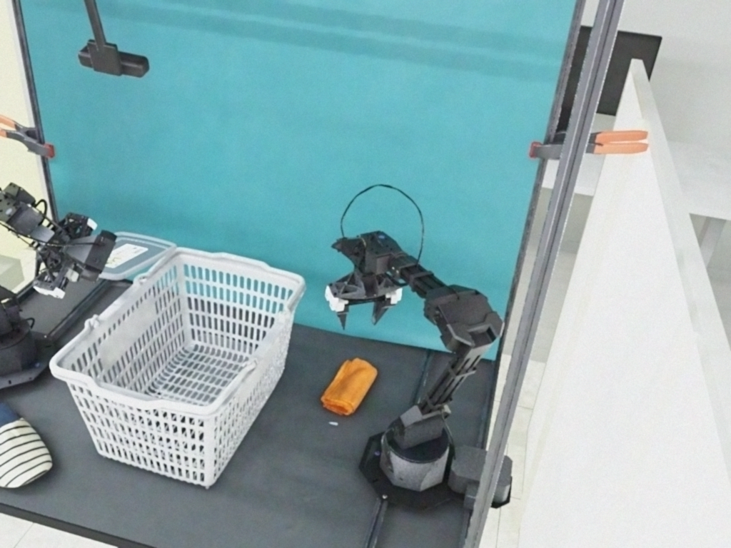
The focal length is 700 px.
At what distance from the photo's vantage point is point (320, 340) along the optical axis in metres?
1.75

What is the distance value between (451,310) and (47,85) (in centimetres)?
115.6

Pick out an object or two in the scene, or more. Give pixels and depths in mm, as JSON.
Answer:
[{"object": "orange folded cloth", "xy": [359, 379], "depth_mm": 1590}, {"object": "grey shopping basket", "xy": [69, 352], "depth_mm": 1261}]

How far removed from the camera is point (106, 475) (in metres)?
1.34

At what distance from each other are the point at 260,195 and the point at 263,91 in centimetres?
25.2

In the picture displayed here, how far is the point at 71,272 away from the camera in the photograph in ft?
4.09

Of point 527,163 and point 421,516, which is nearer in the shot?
point 421,516

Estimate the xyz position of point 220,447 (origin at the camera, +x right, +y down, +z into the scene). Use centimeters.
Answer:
(-26.6, 31.9, 128.5)

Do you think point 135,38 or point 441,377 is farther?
point 135,38

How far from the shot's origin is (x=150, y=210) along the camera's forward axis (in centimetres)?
176.1

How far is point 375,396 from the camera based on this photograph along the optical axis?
1591mm

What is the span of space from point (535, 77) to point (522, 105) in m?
0.06

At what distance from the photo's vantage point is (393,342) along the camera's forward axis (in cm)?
174.0

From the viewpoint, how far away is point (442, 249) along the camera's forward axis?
1601 millimetres

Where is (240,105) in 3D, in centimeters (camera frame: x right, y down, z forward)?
(-27.8, -37.3, 154.7)

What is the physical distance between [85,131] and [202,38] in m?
0.42

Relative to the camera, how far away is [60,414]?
4.819 feet

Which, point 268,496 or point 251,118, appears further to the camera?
point 251,118
